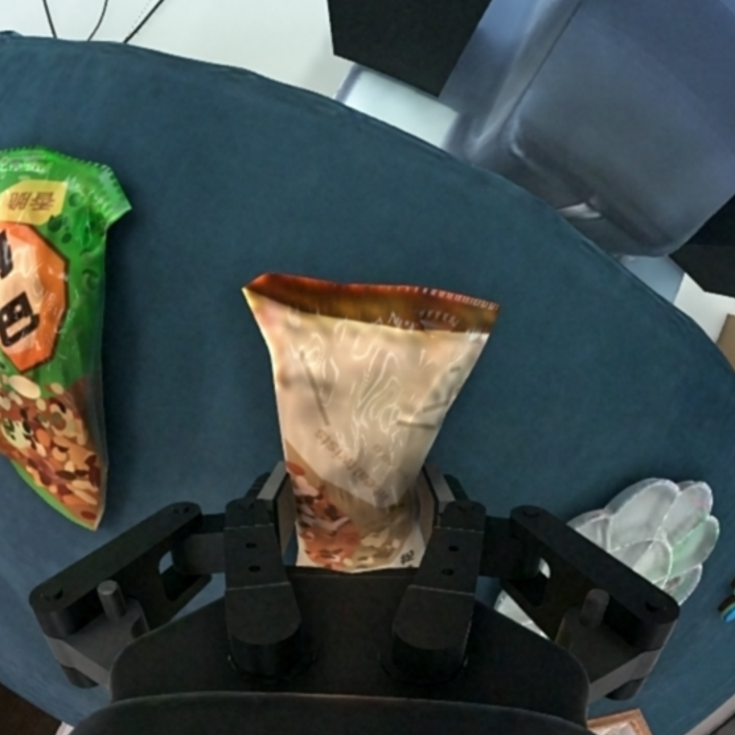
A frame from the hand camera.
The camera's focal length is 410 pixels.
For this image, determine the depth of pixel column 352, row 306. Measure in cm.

11.4 cm

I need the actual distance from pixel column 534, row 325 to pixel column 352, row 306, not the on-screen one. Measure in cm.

8.6 cm

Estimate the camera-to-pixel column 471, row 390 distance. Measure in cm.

16.6 cm

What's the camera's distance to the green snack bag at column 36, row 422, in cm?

13.7 cm

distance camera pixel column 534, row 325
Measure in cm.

15.9 cm

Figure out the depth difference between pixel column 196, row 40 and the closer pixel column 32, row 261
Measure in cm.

53.3 cm

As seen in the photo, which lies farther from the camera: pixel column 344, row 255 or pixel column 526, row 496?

Pixel column 526, row 496

